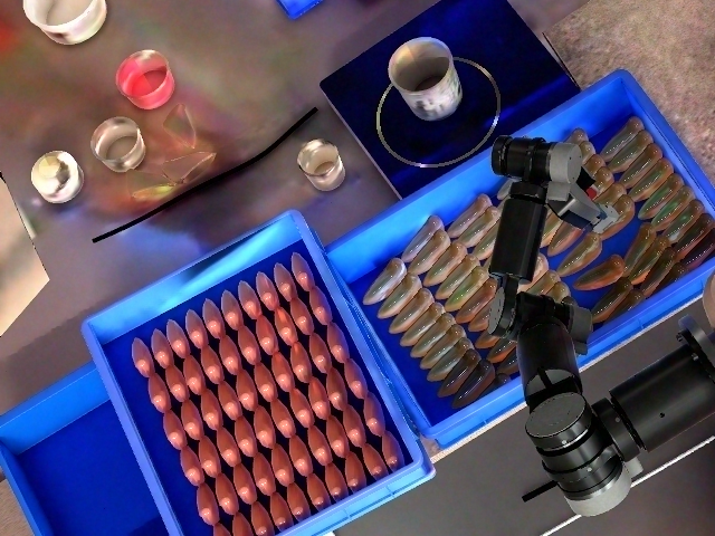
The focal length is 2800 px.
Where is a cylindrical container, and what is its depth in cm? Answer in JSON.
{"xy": [435, 92], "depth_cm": 462.8}
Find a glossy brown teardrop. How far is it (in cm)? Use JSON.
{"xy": [434, 332], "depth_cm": 452.4}
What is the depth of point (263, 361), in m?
4.520
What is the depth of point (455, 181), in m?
4.596
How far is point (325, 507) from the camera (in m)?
4.323
